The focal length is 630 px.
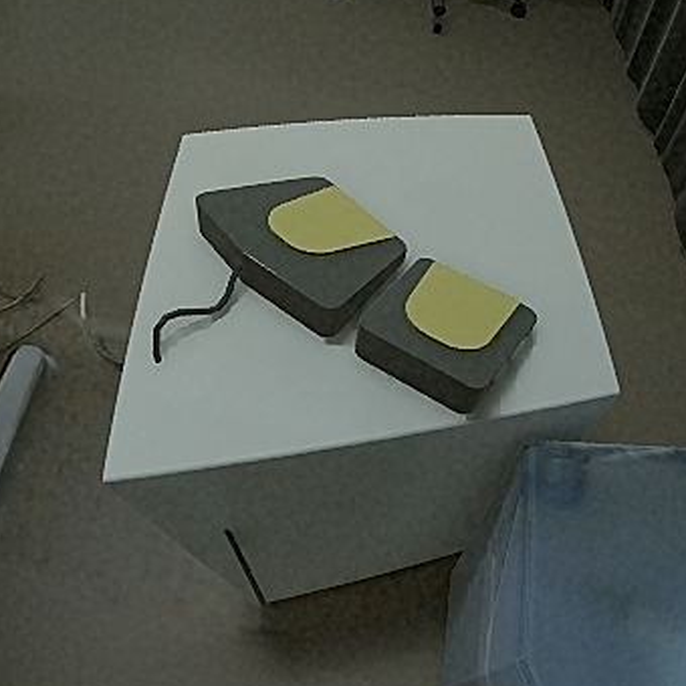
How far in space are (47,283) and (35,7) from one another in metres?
1.290

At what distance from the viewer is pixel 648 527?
18.30 inches

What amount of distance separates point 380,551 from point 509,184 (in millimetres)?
429

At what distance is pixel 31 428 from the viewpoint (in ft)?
2.855

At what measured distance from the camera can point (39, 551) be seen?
765mm

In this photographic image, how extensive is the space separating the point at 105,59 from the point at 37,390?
3.374ft

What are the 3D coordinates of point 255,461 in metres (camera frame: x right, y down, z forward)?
(-0.063, 0.084, 0.439)

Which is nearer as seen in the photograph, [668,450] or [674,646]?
[674,646]

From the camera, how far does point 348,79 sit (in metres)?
1.464

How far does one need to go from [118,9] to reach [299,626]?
1.786 metres

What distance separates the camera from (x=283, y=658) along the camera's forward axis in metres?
0.718

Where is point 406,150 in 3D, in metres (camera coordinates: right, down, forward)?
(0.068, -0.208, 0.654)

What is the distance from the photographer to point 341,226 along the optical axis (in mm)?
540

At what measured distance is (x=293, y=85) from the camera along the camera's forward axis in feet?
4.694

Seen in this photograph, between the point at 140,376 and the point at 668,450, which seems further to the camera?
the point at 668,450

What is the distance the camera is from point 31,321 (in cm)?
98.2
